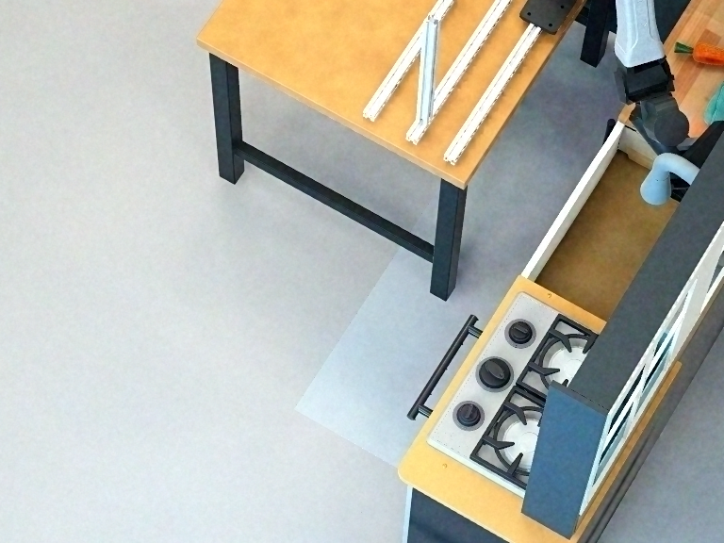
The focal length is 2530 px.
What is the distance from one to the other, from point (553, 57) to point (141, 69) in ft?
2.519

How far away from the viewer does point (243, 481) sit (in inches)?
172.48

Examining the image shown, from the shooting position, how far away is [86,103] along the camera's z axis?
467.5 centimetres

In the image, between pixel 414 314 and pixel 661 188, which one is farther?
pixel 414 314

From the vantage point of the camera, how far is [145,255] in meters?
4.552

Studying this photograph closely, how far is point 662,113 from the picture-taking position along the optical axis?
12.520 feet

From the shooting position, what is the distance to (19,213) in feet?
15.033

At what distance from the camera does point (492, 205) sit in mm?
4602

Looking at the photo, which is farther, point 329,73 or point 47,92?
point 47,92

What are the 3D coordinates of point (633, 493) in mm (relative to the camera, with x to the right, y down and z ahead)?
(471, 384, 4383)

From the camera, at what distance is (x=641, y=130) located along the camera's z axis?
3.899 m

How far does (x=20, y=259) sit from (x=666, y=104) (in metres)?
1.316

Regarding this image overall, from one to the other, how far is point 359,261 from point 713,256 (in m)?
1.135

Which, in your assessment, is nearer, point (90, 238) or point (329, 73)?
point (329, 73)

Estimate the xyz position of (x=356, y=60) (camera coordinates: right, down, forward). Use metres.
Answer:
(-0.008, -0.343, 4.123)

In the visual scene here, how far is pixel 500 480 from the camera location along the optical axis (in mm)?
3817

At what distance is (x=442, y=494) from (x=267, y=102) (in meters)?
1.120
